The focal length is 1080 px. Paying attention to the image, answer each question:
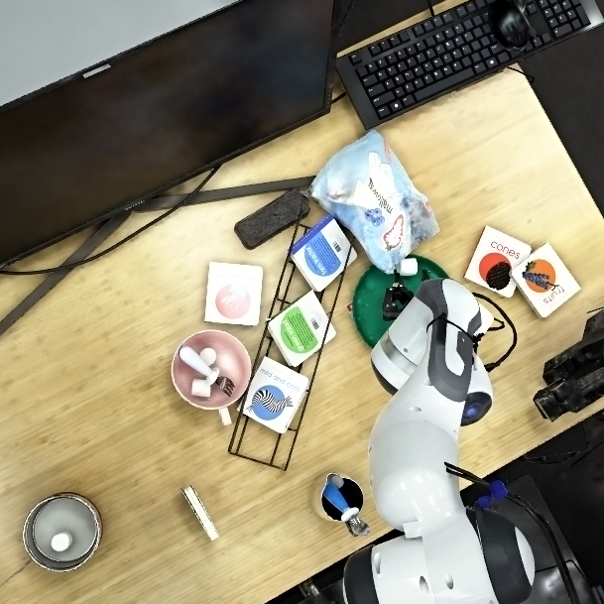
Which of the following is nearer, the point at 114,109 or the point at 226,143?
the point at 114,109

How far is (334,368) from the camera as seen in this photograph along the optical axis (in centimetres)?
181.9

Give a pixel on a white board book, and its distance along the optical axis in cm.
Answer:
(279, 383), 176.7 cm

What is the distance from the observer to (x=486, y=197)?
1888 mm

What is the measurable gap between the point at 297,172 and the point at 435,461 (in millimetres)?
751

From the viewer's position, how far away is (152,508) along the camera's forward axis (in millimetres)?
1754

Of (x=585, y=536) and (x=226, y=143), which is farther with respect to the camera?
(x=585, y=536)

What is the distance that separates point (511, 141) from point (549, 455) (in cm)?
97.4

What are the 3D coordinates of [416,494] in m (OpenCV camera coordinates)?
(0.128, 0.216, 1.217)

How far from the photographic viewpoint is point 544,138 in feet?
6.282

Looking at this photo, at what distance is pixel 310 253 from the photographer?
1.790 metres

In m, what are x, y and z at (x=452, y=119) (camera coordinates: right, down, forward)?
(0.264, -0.320, 1.898)

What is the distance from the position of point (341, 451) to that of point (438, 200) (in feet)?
1.521

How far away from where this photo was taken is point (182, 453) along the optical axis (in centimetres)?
177.1

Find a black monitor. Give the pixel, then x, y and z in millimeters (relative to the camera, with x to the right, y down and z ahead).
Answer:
(37, 172), at (-364, -178, 1490)

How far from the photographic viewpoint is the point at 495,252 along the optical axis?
6.120ft

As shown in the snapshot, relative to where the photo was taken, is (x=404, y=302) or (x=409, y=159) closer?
(x=404, y=302)

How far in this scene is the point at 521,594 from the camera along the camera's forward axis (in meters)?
1.189

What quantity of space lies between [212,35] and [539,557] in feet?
3.455
